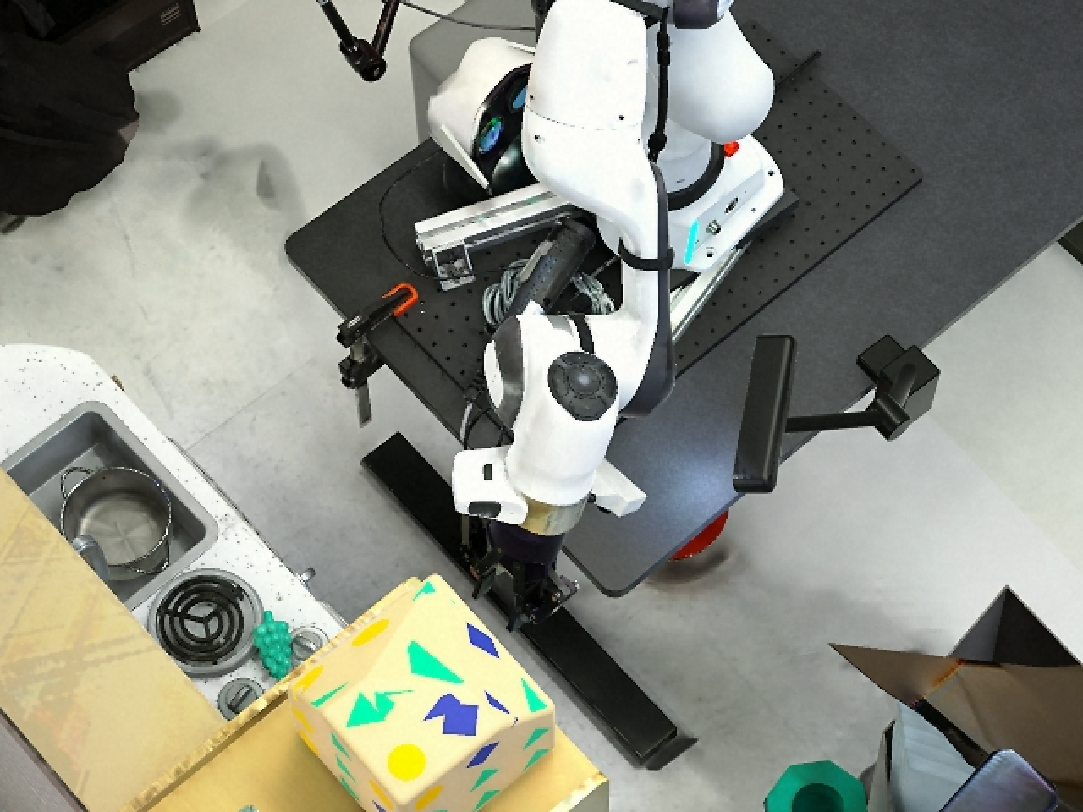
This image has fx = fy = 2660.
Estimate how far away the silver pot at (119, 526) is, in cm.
315.0
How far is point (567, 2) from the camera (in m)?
2.388
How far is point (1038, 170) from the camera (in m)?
3.196
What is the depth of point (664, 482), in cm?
299.9
